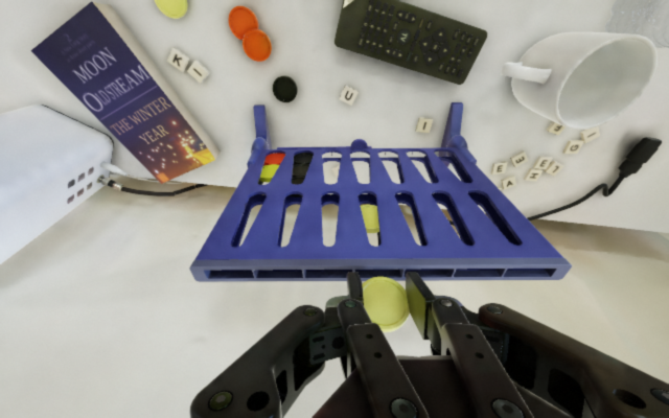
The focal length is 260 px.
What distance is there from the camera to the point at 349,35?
0.931 ft

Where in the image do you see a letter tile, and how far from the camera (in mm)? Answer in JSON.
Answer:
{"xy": [178, 56], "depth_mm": 314}

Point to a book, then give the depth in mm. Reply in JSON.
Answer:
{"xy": [142, 106], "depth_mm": 326}

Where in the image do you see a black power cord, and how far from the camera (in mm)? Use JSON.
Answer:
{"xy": [633, 156], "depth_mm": 378}

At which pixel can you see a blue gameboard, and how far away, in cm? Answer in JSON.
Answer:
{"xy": [522, 250], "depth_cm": 18.7}

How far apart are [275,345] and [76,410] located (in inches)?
10.35

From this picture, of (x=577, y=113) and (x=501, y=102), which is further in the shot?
(x=501, y=102)

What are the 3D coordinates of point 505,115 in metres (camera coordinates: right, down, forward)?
(0.234, -0.128, 0.359)

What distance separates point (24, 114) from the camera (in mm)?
324

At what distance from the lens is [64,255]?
1.098 ft

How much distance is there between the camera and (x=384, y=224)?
21.2cm

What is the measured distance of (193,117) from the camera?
359 millimetres

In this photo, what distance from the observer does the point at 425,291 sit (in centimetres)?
13.5

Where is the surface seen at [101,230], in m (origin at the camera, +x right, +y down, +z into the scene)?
(-0.335, 0.031, 0.377)

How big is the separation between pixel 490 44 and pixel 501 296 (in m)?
0.35

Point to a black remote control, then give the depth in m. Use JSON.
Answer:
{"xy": [386, 31], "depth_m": 0.281}

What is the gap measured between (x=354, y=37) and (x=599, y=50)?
259 millimetres

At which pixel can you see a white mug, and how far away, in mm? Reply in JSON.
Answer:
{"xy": [578, 62], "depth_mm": 233}

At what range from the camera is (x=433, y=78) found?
0.33m

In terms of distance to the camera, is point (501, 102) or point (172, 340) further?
point (501, 102)

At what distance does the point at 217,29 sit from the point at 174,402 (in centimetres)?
38.7

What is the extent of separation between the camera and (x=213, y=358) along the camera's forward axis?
268mm

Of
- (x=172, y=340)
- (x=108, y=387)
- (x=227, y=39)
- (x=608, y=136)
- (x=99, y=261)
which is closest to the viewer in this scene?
(x=108, y=387)
